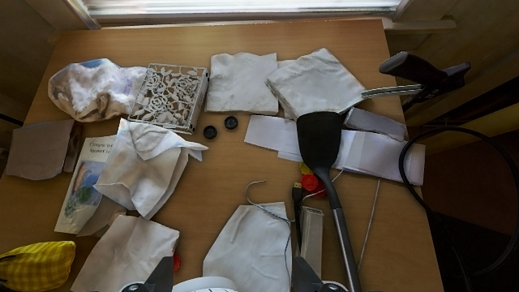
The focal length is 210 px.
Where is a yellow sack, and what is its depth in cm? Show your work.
Pixel: (53, 260)
Edge pixels: (16, 248), (20, 291)
Span in the image = √((20 - 16)² + (291 - 248)²) = 43 px
Physical span ≈ 7.3 cm
Distance from the camera = focal length · physical span / span in the image = 210 · 7.3 / 43 = 35.7 cm
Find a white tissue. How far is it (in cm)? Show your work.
Pixel: (238, 254)
Edge pixels: (218, 236), (286, 269)
Span in the image = √((286 - 218)² + (269 - 236)²) = 76 px
Physical span ≈ 13.3 cm
Distance from the camera = focal length · physical span / span in the image = 210 · 13.3 / 76 = 36.8 cm
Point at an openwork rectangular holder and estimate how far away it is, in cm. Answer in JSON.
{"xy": [199, 95], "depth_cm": 46.7}
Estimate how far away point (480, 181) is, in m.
1.05
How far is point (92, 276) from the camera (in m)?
0.39
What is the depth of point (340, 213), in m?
0.36
